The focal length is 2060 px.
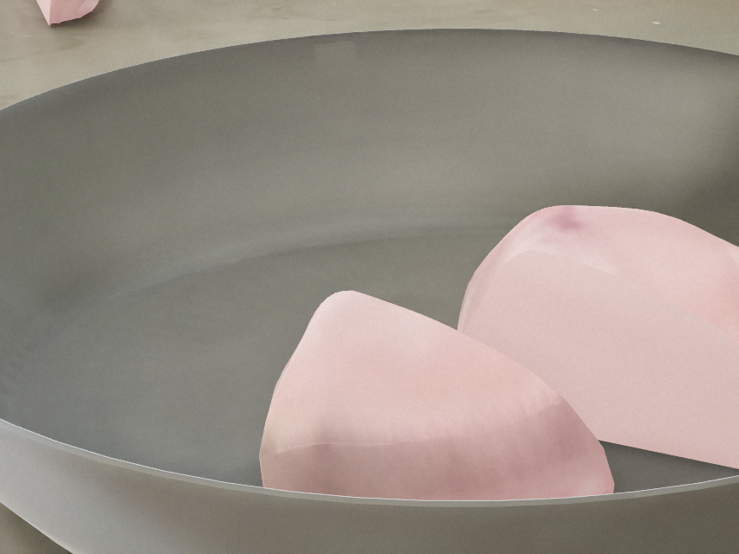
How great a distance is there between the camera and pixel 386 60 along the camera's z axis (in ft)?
1.910

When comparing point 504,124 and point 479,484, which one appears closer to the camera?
point 479,484

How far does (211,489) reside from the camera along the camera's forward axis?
348mm

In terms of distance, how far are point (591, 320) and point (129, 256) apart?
149mm

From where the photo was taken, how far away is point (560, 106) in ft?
1.897

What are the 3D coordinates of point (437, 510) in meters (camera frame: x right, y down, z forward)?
(0.011, 0.039, 0.341)

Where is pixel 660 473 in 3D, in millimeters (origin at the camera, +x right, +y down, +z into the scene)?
(62, 42, 440)

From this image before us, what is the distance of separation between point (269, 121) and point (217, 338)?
0.301 ft

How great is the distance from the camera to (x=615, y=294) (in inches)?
17.23

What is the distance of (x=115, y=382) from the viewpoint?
0.482m

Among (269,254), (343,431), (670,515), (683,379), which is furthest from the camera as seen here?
(269,254)

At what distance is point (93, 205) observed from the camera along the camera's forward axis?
1.776 ft

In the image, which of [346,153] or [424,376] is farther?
[346,153]

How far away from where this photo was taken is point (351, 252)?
0.550 metres

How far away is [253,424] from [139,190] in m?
0.112

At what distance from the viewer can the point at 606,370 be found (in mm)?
446

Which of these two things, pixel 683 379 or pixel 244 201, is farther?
pixel 244 201

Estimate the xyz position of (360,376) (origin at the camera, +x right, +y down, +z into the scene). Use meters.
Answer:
(-0.002, 0.020, 0.405)

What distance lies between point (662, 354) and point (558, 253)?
0.031 metres

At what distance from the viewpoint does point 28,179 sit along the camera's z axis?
526 mm

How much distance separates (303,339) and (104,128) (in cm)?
15.1

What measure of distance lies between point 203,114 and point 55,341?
3.65 inches

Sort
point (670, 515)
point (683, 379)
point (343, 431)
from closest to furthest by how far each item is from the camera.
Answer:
1. point (670, 515)
2. point (343, 431)
3. point (683, 379)
